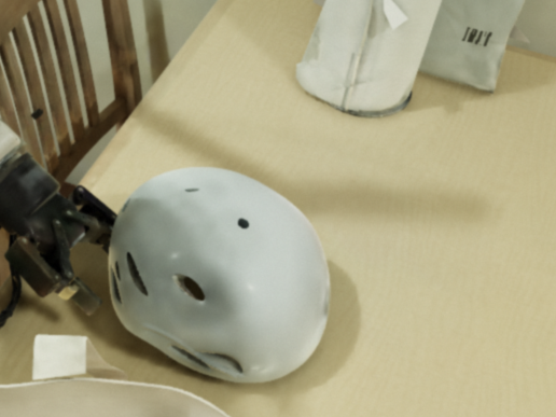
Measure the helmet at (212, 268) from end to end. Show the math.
Actual span ≈ 23.9 cm
Edge pixels: (115, 220), (325, 325)
Span in pixels = √((325 − 115)² + (325 − 220)²) = 235 px
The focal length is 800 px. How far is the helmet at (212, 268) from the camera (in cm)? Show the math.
Depth = focal length × actual span / span in pixels = 800 × 23.9 / 235 = 81.4 cm
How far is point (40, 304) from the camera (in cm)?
88.7
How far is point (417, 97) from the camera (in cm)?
117.5
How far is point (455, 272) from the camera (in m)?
0.947
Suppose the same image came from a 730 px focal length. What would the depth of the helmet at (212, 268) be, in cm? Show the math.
Depth = focal length × actual span / span in pixels = 730 × 23.9 / 235 = 74.2 cm
